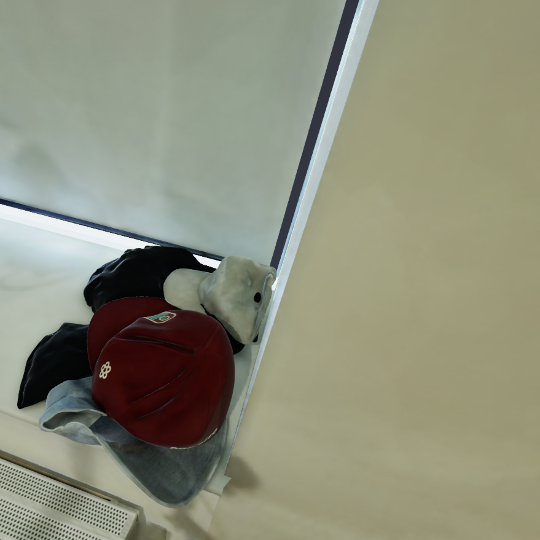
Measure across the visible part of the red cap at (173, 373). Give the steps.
Physical size ≈ 19.0 cm
Endpoints: (92, 373), (235, 373)
Apparent size = 235 − 92 = 143 px
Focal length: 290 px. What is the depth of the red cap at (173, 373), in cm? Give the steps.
Distance from the camera = focal length × physical size / apparent size = 290 × 19.0 / 143 = 38.5 cm
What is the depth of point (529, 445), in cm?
24.6
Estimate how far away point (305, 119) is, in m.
0.560
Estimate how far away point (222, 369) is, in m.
0.380
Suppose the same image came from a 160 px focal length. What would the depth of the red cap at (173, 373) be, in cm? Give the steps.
Distance from the camera = focal length × physical size / apparent size = 160 × 19.0 / 143 = 21.3 cm
